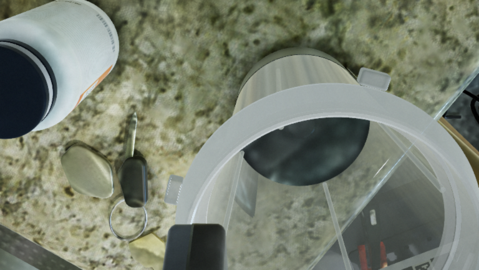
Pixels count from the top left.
- end effector advance needed to reach the white bottle at 83,37: 15.6 cm
- required lateral move for the white bottle at 83,37: Left
- fingertip-to-keys at 132,188 lateral offset: Left: 5.7 cm
- the spot at pixel 29,83 distance (gripper tips): 13.0 cm
- required lateral move for the spot at pixel 52,179: Left
- the keys at 132,188 depth: 34.3 cm
